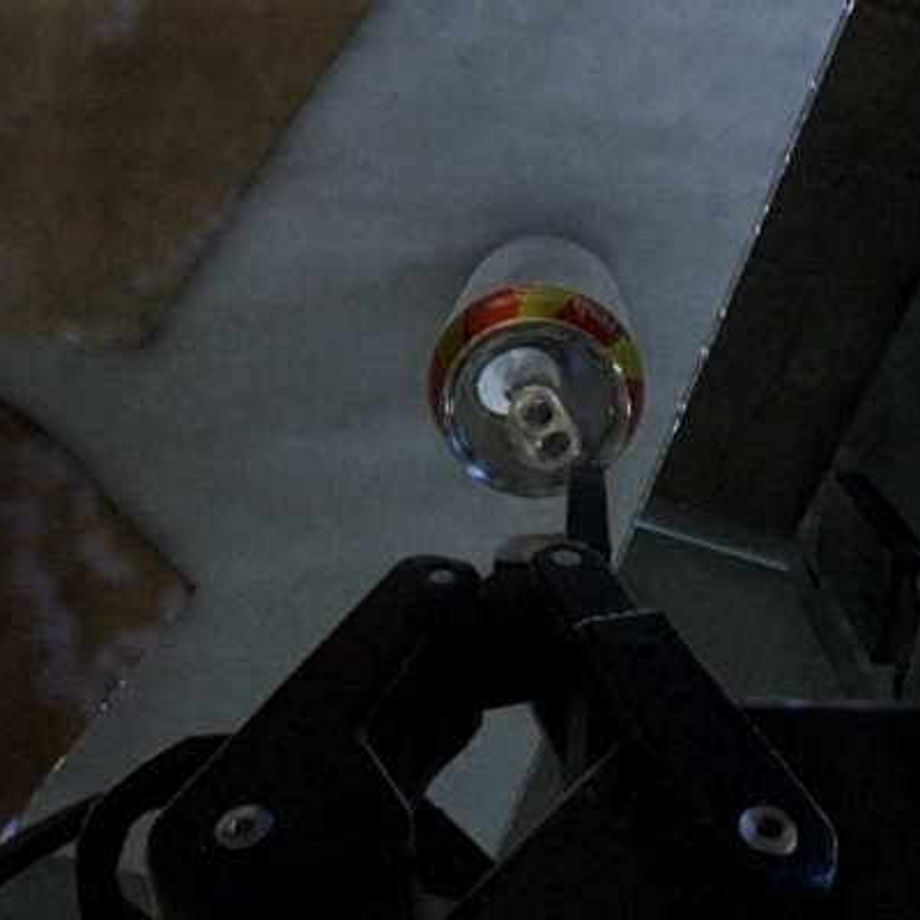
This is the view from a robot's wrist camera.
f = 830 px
How far is the red soda can at (560, 378) displaced sideways from the gripper fingers?
Options: 3.2 cm left | 3.2 cm right
Answer: 3.2 cm left
How far is pixel (304, 134) displaced sideways from the gripper fingers?
Options: 13.2 cm left | 13.2 cm right
Answer: 13.2 cm left
How far is pixel (33, 316) displaced sideways from the gripper fingers?
Options: 19.8 cm left | 19.8 cm right
Answer: 19.8 cm left
Determine the axial distance between the fingertips and the red soda can at (560, 378).
Options: 3.5 cm | 6.9 cm
Answer: 6.9 cm
Say whether I should move up or down, in my camera's view, to point at pixel (304, 134).
Options: up | down
Answer: up
